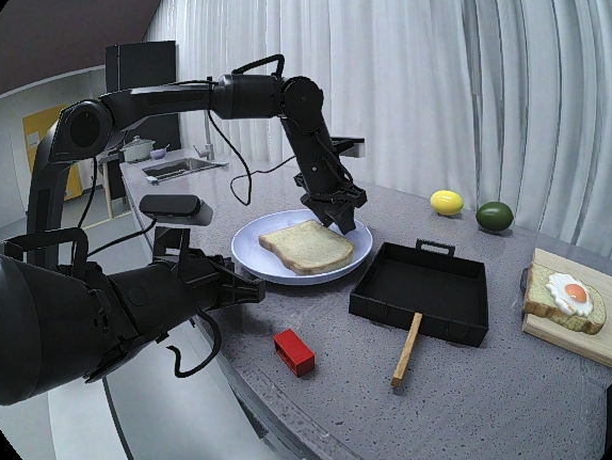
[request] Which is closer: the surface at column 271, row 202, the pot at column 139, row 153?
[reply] Of the surface at column 271, row 202 and the pot at column 139, row 153, nearest the camera position is the surface at column 271, row 202.
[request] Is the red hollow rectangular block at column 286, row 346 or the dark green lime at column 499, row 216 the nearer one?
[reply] Between the red hollow rectangular block at column 286, row 346 and the dark green lime at column 499, row 216, the one closer to the camera is the red hollow rectangular block.
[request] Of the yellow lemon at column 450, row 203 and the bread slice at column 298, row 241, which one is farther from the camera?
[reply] Of the bread slice at column 298, row 241 and the yellow lemon at column 450, row 203, the camera is farther from the yellow lemon.
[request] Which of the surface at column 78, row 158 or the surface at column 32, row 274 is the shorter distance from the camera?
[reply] In the depth comparison of the surface at column 78, row 158 and the surface at column 32, row 274, the closer one is the surface at column 32, row 274.
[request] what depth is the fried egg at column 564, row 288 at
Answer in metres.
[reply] Measured from the camera, the fried egg at column 564, row 288 is 0.207 meters away.
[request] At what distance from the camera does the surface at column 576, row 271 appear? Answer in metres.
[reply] Along the camera's viewing axis, the surface at column 576, row 271 is 0.262 meters out.
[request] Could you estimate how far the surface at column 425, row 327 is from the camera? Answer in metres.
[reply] Looking through the camera, the surface at column 425, row 327 is about 0.240 meters away.
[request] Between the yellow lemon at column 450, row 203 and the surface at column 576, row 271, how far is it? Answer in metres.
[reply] The straight-line distance between the surface at column 576, row 271 and the yellow lemon at column 450, row 203 is 0.311 meters.
